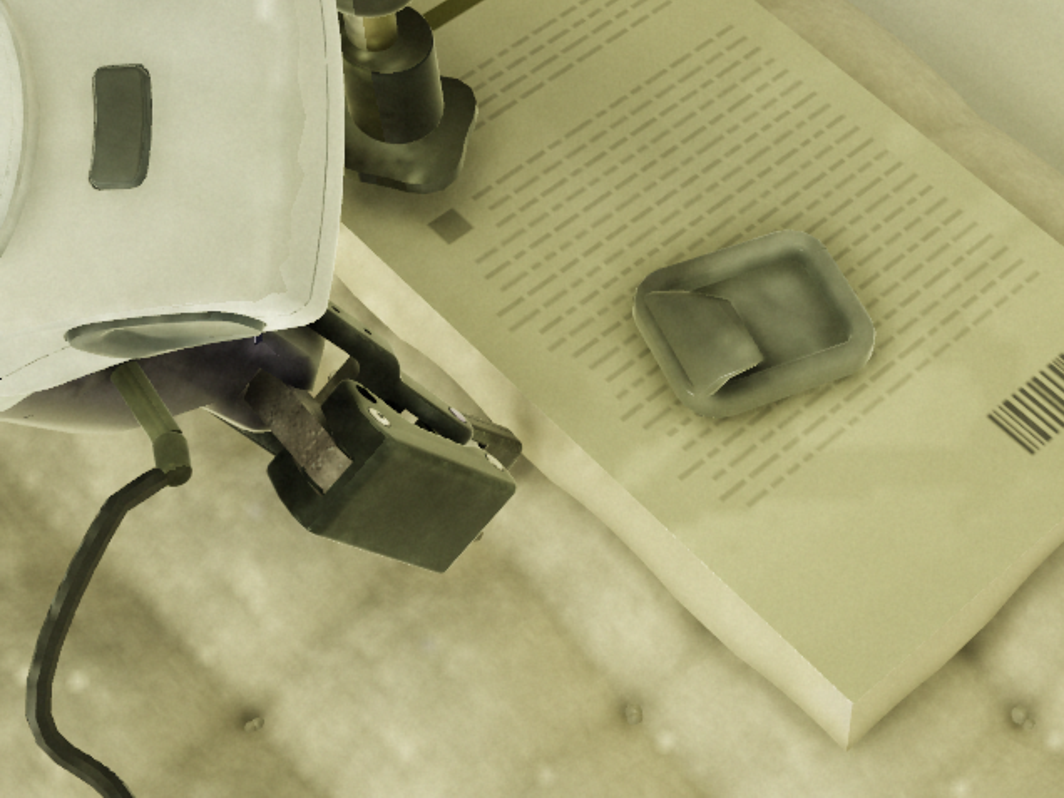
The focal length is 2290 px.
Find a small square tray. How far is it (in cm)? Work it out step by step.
Position in the image: (698, 337)
Endpoints: (654, 357), (851, 288)
Span in pixels = sqrt((851 - 654)^2 + (357 - 288)^2) = 209 px
Physical span ≈ 5.3 cm
Distance from the camera = focal length * physical span / span in pixels = 2290 * 5.3 / 209 = 58.1 cm
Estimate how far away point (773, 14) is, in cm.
65.5
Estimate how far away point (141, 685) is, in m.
0.550
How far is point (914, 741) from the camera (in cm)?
53.8
